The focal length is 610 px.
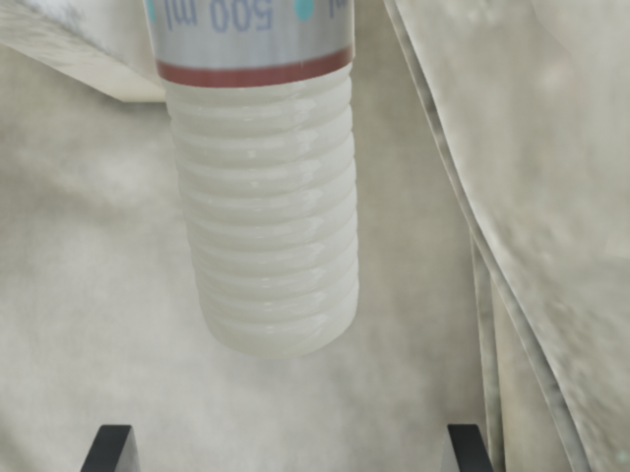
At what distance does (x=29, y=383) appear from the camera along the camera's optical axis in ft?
0.807

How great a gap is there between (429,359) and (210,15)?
0.475 feet

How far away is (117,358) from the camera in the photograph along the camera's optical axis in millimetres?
242

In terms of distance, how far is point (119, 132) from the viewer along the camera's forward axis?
9.79 inches

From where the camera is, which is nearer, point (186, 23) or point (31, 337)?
point (186, 23)

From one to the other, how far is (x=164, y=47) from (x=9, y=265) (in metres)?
0.130

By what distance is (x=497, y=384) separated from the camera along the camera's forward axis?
18.3 cm

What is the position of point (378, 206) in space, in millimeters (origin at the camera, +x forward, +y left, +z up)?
(245, -25, 12)

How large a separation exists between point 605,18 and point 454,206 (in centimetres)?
15.9

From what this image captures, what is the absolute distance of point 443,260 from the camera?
23.8 cm

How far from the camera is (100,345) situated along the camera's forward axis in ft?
0.798

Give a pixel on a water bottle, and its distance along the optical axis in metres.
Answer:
(294,200), 0.186 metres

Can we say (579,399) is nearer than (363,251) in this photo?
Yes

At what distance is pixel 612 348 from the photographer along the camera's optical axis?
0.353 ft

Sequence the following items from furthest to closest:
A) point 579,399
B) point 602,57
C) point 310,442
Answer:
point 310,442 → point 579,399 → point 602,57

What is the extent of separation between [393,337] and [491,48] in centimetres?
14.3

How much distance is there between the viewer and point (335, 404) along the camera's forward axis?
23.1 centimetres

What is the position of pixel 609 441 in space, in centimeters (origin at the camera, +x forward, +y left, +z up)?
(11.9, -5.7, -4.0)
